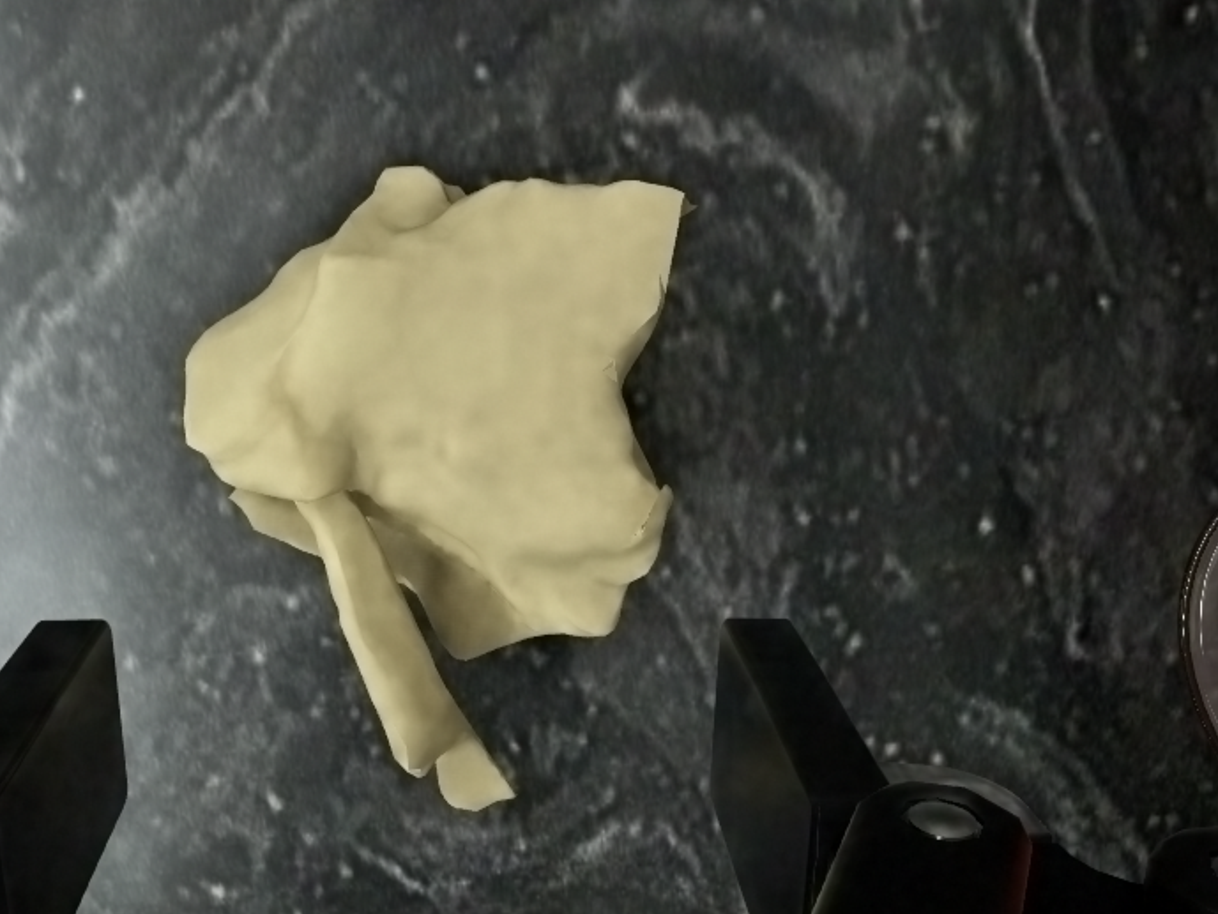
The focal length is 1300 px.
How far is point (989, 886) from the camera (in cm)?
8.4
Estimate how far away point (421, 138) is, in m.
0.193
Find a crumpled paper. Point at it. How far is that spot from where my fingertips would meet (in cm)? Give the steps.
Where the fingertips would meet: at (420, 680), depth ~ 14.2 cm
Crumpled paper: at (456, 483), depth ~ 17.1 cm
Ahead = object depth - fingertip depth = 17.1 - 14.2 = 2.9 cm
Right of the fingertips ~ 0.4 cm
Down from the fingertips ~ -2.2 cm
Straight-line distance = sqrt(ahead**2 + right**2 + down**2) = sqrt(2.9**2 + 0.4**2 + (-2.2)**2) = 3.7 cm
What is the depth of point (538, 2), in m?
0.187
